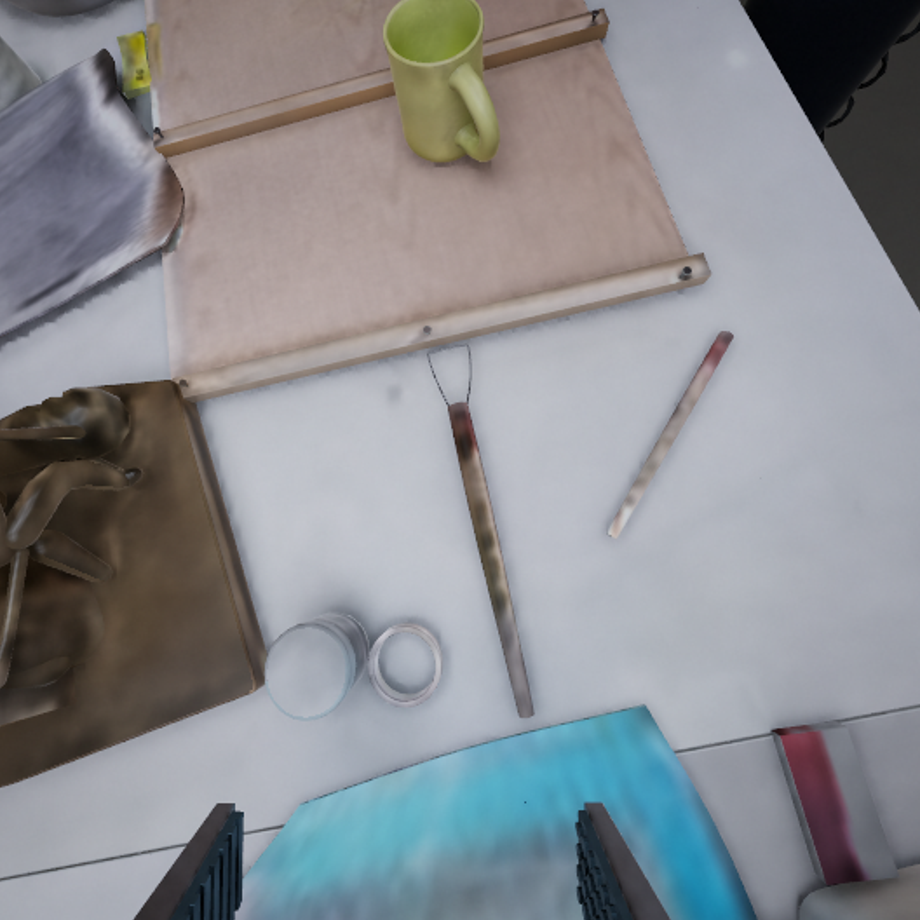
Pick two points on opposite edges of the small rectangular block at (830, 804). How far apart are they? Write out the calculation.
Physical size ≈ 4.5 cm
Edge pixels: (798, 815), (869, 792)
Size in pixels = sqrt((869 - 798)^2 + (815 - 792)^2) = 75 px
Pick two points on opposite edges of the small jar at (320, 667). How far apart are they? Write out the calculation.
Physical size ≈ 5.7 cm
Edge pixels: (284, 631), (346, 694)
Size in pixels = sqrt((346 - 284)^2 + (694 - 631)^2) = 88 px
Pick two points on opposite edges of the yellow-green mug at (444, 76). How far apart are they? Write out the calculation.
Physical size ≈ 7.2 cm
Edge pixels: (394, 84), (482, 71)
Size in pixels = sqrt((482 - 394)^2 + (84 - 71)^2) = 89 px
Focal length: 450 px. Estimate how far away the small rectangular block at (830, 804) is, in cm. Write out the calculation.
Depth = focal length * physical size / size in pixels = 450 * 4.5 / 75 = 27.0 cm
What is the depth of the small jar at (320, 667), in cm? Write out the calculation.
Depth = focal length * physical size / size in pixels = 450 * 5.7 / 88 = 29.1 cm
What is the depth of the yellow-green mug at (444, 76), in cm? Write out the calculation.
Depth = focal length * physical size / size in pixels = 450 * 7.2 / 89 = 36.4 cm
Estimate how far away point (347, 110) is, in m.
0.459
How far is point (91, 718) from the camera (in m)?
0.325
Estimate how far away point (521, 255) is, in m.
0.399
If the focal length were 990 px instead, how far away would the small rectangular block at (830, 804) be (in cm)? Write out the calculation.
Depth = focal length * physical size / size in pixels = 990 * 4.5 / 75 = 59.4 cm
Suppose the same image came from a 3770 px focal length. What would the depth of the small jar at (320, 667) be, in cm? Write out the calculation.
Depth = focal length * physical size / size in pixels = 3770 * 5.7 / 88 = 244.2 cm
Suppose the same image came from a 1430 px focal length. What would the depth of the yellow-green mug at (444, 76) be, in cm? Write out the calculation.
Depth = focal length * physical size / size in pixels = 1430 * 7.2 / 89 = 115.7 cm
